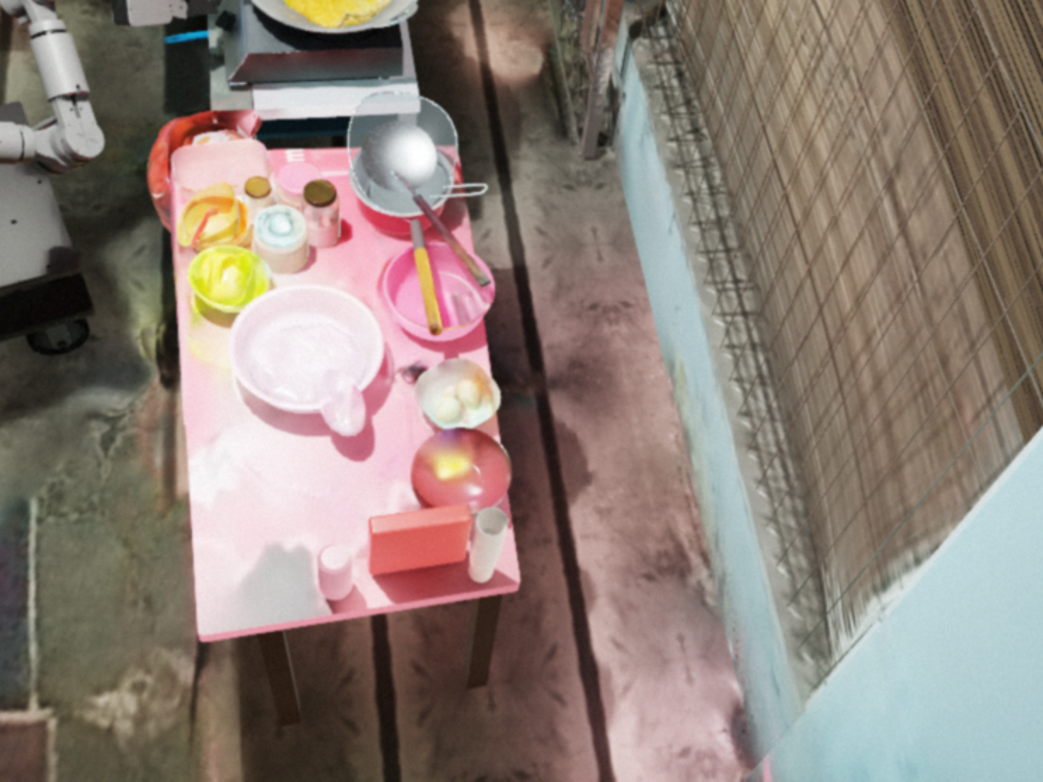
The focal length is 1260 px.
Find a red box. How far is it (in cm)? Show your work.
Pixel: (410, 548)
Edges: (367, 546), (469, 531)
Size in the image = √((469 − 367)² + (546 − 531)²) = 103 px
Real size ≈ 17.0 cm
Depth = focal length × real size ÷ size in the image = 1260 × 17.0 ÷ 103 = 208.0 cm
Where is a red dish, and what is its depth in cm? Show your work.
Pixel: (487, 478)
Edges: (413, 460), (511, 478)
Size in the image = √((511 − 413)² + (478 − 460)²) = 100 px
Real size ≈ 17.7 cm
Depth = focal length × real size ÷ size in the image = 1260 × 17.7 ÷ 100 = 223.0 cm
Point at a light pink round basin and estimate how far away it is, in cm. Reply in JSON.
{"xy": [320, 302], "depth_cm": 241.8}
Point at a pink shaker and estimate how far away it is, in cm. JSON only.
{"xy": [334, 580], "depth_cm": 207.6}
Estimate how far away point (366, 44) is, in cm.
270.0
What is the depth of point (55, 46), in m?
2.21
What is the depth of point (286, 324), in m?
2.38
